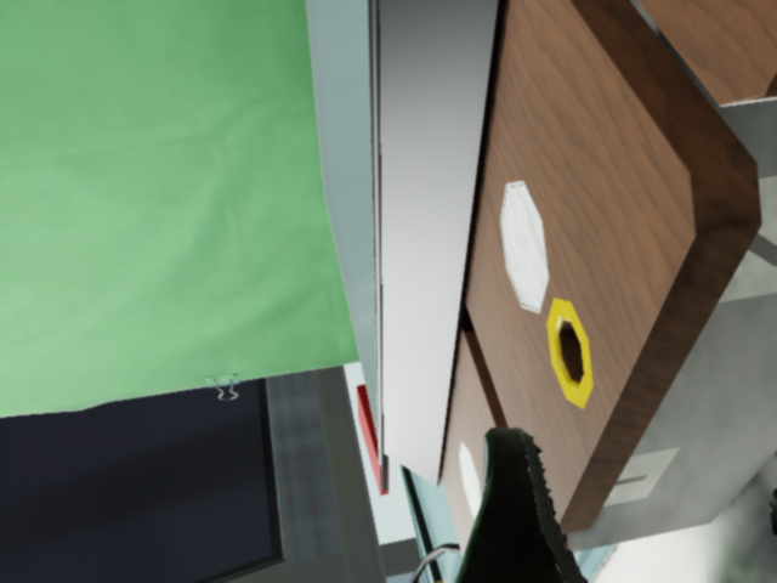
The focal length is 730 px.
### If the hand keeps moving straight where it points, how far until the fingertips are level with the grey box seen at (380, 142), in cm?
About 10.1 centimeters

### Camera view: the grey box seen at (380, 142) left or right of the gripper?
Left

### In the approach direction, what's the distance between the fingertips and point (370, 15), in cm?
About 8.3 centimeters

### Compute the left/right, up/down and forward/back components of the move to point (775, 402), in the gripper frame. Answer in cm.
8.8 centimeters right, 5.2 centimeters down and 11.2 centimeters forward

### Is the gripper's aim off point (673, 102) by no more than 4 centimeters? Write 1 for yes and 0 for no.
0

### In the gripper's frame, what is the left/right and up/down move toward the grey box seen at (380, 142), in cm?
4.4 centimeters left and 3.7 centimeters up

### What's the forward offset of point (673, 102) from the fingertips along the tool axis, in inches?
About 0.2 inches

